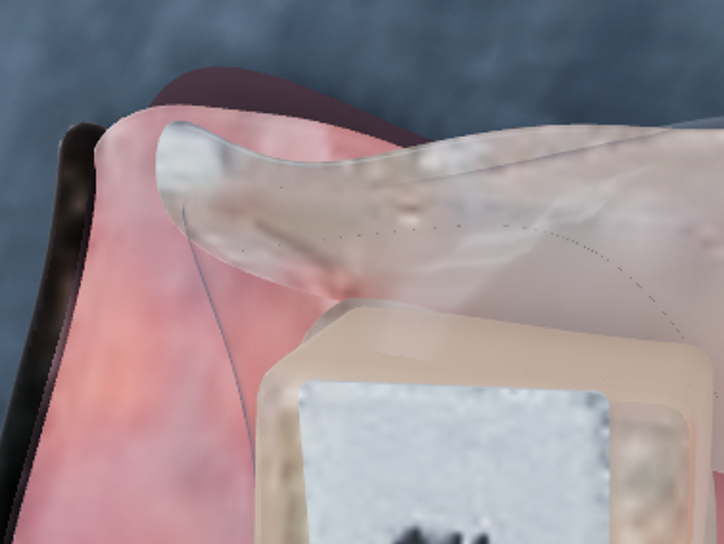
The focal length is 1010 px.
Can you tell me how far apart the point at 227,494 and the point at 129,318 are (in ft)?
0.130

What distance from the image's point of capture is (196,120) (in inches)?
7.92

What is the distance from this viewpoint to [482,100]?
219 mm

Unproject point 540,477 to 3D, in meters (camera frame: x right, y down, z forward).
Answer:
(0.027, 0.031, 0.152)

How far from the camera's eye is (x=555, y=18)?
0.215 metres

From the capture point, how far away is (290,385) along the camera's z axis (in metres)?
0.160

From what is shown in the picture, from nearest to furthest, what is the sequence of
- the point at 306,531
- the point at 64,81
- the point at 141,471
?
the point at 306,531, the point at 141,471, the point at 64,81

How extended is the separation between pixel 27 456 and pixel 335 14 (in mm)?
111

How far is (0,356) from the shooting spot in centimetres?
23.8

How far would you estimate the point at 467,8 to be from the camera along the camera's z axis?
0.715ft

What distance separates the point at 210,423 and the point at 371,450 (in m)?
0.057

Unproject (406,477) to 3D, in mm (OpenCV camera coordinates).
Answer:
(7, 31, 155)

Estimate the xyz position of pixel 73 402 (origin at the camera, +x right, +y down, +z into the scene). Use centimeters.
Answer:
(-5.6, 2.6, 20.8)

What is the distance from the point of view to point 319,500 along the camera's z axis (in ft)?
0.517

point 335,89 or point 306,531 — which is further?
point 335,89

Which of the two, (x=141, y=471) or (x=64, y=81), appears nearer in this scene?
(x=141, y=471)

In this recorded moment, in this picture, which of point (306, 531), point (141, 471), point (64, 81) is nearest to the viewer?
point (306, 531)

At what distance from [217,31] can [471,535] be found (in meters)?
0.127

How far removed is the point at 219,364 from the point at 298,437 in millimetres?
47

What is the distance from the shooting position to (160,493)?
0.206 metres

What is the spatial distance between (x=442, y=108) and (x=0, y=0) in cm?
10.1

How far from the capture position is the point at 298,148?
7.81 inches
